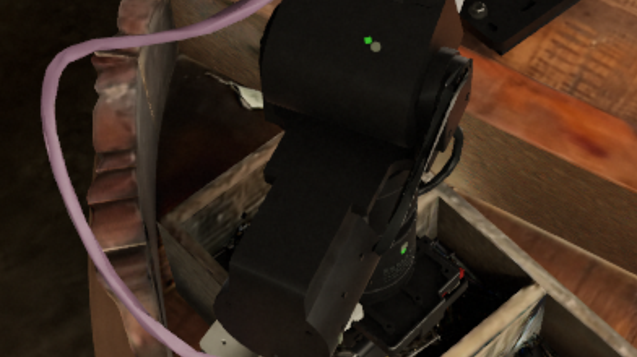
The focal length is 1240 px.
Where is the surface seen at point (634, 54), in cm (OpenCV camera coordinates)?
(24.2, -9.5, 95.0)

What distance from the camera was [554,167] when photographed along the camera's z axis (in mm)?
806

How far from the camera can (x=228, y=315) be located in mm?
549

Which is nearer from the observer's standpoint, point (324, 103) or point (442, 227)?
point (324, 103)

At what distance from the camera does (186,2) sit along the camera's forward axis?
91.2 centimetres

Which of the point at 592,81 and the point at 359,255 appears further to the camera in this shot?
the point at 592,81

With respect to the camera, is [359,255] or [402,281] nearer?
[359,255]

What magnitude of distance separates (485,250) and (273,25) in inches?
11.86

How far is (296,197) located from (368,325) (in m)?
0.129

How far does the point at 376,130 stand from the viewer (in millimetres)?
520

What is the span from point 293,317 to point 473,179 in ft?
1.215

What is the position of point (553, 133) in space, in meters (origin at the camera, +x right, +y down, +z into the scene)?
(0.152, -0.029, 0.804)

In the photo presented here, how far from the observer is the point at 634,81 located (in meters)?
0.935

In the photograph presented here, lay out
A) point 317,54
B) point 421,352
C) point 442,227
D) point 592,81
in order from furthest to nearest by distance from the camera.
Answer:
point 592,81
point 442,227
point 421,352
point 317,54

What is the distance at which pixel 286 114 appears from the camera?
560 millimetres

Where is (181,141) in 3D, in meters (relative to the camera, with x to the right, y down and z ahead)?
(-0.102, -0.027, 0.922)

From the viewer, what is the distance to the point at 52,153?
1.835 ft

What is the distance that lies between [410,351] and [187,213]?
6.39 inches

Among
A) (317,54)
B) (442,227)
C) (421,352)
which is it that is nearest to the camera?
(317,54)

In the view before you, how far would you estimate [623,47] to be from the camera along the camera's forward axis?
954 millimetres

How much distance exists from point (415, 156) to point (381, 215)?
0.051 meters

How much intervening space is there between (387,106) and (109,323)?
39.6 centimetres

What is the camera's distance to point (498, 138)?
2.683ft
